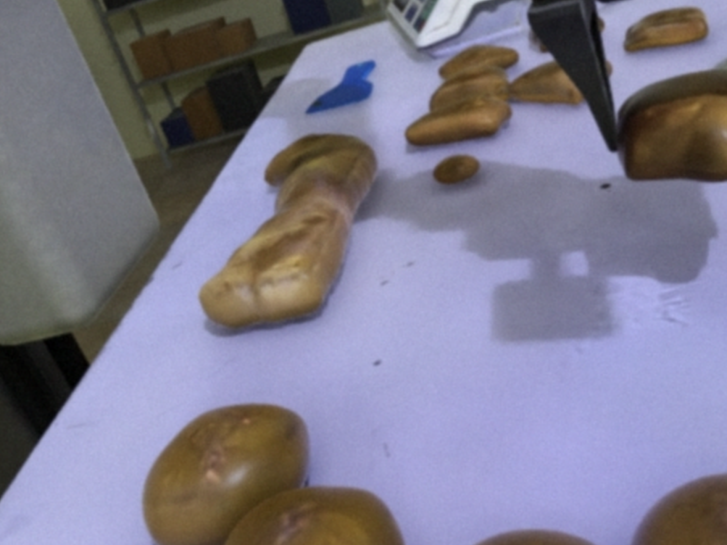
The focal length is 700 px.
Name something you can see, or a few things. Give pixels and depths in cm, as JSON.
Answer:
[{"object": "brown dough portion", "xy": [658, 128], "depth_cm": 27.4}, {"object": "long brown dough log", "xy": [303, 239], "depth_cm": 39.2}, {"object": "blue plastic scraper", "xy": [348, 94], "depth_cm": 78.6}]

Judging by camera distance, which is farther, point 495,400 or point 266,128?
point 266,128

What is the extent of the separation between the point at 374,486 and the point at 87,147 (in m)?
0.394

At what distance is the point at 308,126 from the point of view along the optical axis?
73.3cm

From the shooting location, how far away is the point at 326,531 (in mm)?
203

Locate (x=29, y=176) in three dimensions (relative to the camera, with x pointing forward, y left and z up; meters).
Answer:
(0.467, 0.222, 0.064)

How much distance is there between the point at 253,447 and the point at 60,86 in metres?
0.386

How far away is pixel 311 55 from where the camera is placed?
43.61 inches

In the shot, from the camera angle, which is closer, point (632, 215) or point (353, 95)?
point (632, 215)

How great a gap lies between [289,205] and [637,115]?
224 millimetres

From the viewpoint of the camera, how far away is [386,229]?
1.484 ft

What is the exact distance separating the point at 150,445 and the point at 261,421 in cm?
9.0

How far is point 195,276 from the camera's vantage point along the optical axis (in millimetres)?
478

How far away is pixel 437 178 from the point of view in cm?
48.1

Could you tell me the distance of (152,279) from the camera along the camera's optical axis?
49.6 centimetres

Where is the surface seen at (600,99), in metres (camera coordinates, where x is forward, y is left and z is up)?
(0.285, -0.097, 0.071)

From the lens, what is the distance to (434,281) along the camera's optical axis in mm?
377

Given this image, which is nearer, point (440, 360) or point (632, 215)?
point (440, 360)
